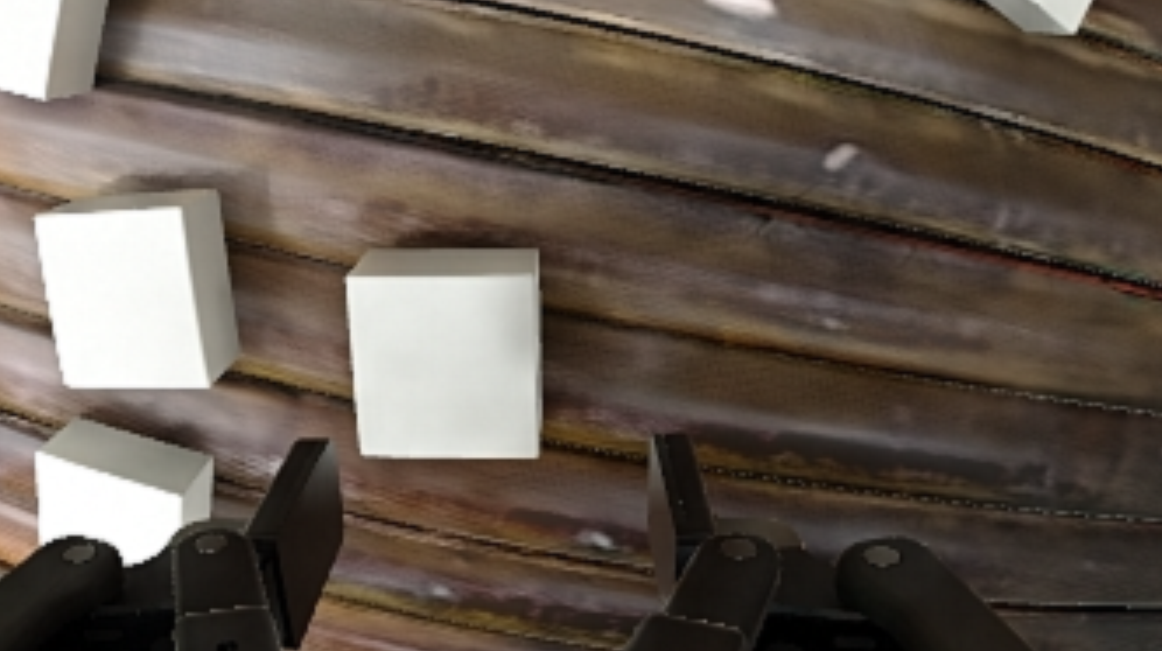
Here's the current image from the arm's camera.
Q1. Can the hand, opened 7 cm, get around the block at pixel (463,390)? Write 1 for yes and 0 for no.
A1. 1

Q2. How far does the camera sit from the block at pixel (463,390)? In centimeters, please.
A2. 21.2 cm

